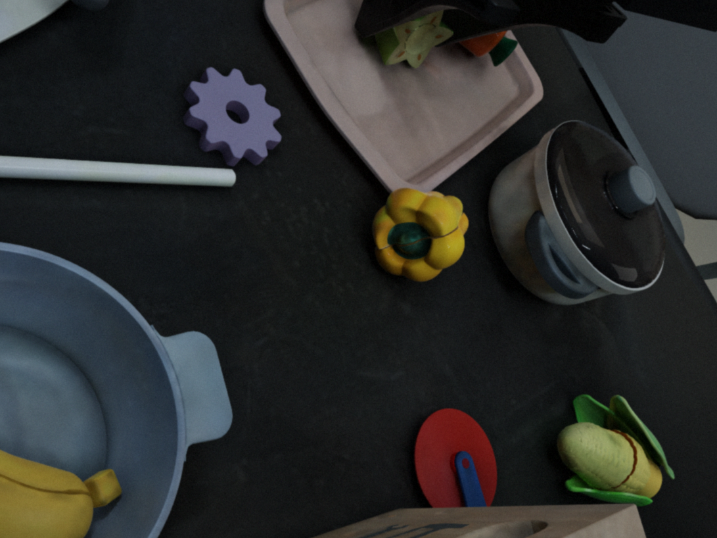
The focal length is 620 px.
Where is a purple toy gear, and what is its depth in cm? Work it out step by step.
Location: (215, 127)
Edge pixels: (192, 81), (267, 149)
Apparent size = √((267 - 192)² + (149 - 81)²) = 101 px
Actual size ≈ 5.0 cm
Distance = focal length × actual size / apparent size = 620 × 5.0 / 101 = 30.7 cm
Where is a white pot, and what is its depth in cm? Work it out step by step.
Location: (526, 253)
Edge pixels: (515, 159), (605, 295)
Apparent size = √((605 - 515)² + (295 - 159)²) = 163 px
Actual size ≈ 10.3 cm
Distance = focal length × actual size / apparent size = 620 × 10.3 / 163 = 39.2 cm
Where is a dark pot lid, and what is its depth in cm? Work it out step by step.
Location: (585, 201)
Edge pixels: (567, 121), (648, 284)
Apparent size = √((648 - 567)² + (284 - 121)²) = 182 px
Actual size ≈ 11.2 cm
Distance = focal length × actual size / apparent size = 620 × 11.2 / 182 = 38.2 cm
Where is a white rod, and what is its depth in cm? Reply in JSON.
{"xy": [204, 175], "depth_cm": 30.0}
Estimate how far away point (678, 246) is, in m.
0.554
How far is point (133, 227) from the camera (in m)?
0.282
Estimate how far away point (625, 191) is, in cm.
37.2
